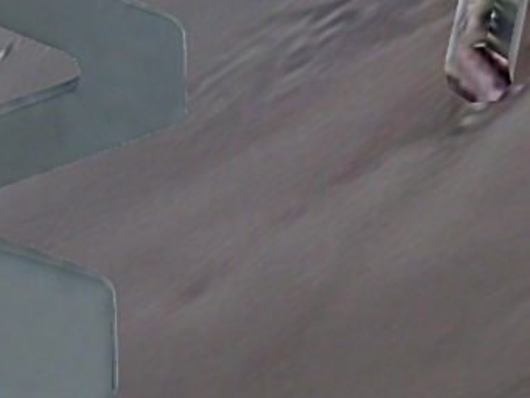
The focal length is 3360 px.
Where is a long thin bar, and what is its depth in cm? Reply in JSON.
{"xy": [490, 19], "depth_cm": 101.9}
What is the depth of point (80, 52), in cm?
46.6
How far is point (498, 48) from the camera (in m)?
1.01
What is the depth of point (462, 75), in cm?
101.3
